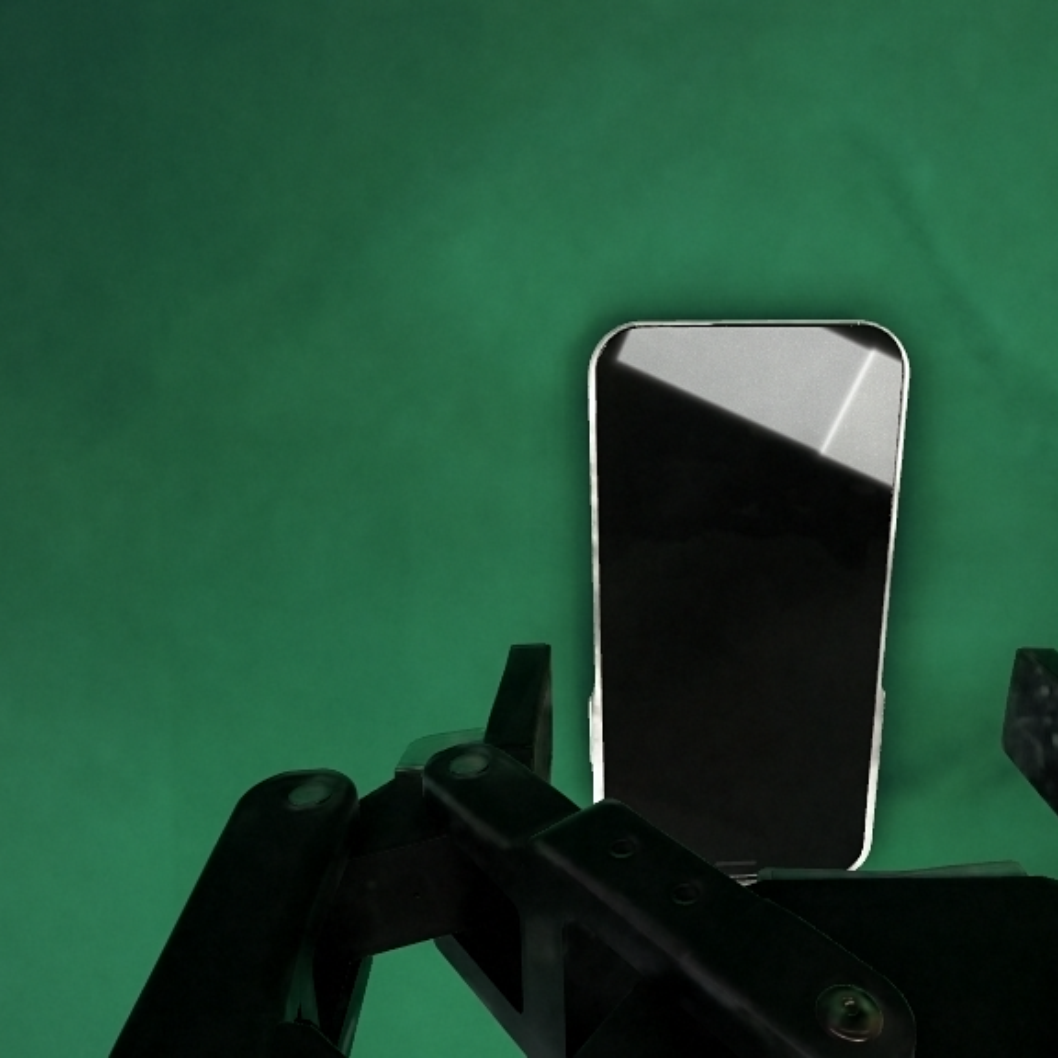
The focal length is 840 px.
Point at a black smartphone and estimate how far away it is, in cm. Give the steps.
Location: (765, 493)
Edge pixels: (593, 602), (889, 602)
Apparent size = 889 − 593 = 296 px
True size ≈ 7.2 cm
Distance from the camera = focal length × true size ÷ apparent size = 840 × 7.2 ÷ 296 = 20.4 cm
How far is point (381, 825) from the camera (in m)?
0.10
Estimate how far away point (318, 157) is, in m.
0.18
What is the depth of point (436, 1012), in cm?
24.5
